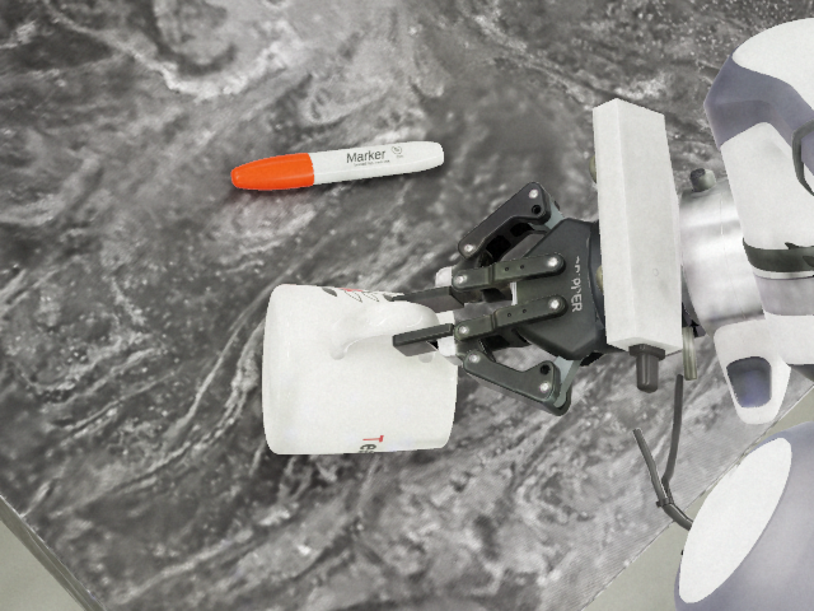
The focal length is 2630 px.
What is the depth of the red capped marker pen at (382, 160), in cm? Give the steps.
Physical size ~ 8.7 cm
Opposite edges: (313, 168), (443, 153)
Size in the image = sqrt((443 - 313)**2 + (168 - 153)**2) = 131 px
Distance from the camera = focal length * physical size / size in the image = 2630 * 8.7 / 131 = 174.7 cm
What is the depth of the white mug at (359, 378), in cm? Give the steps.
Physical size ~ 9.6 cm
Opposite edges: (359, 289), (359, 452)
Size in the image = 452 - 289 = 163 px
Distance from the camera = focal length * physical size / size in the image = 2630 * 9.6 / 163 = 154.9 cm
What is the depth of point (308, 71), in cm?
168.8
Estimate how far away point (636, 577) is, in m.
2.646
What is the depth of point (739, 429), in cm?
165.0
